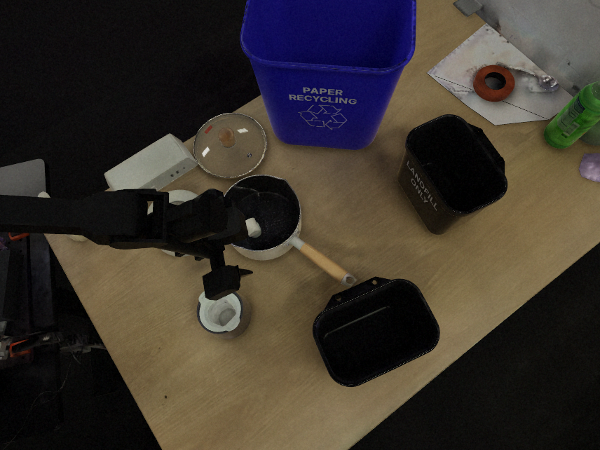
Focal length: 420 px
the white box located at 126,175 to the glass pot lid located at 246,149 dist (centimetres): 26.1
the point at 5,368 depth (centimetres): 85.3
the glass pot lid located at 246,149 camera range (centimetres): 95.7
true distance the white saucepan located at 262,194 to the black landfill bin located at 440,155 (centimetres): 39.7
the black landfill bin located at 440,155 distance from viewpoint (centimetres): 92.1
